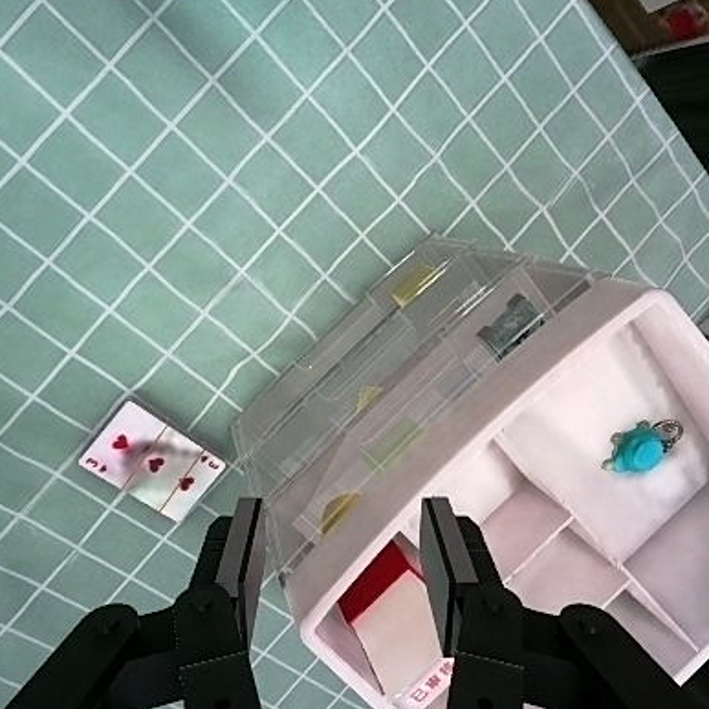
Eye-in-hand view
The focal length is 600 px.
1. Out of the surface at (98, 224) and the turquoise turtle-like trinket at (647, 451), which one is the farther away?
surface at (98, 224)
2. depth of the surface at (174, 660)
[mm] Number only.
122
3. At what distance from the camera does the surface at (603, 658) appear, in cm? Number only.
11.6
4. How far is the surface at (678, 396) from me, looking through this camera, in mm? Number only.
313
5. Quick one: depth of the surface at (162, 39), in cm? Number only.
35.4
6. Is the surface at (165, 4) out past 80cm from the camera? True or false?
False
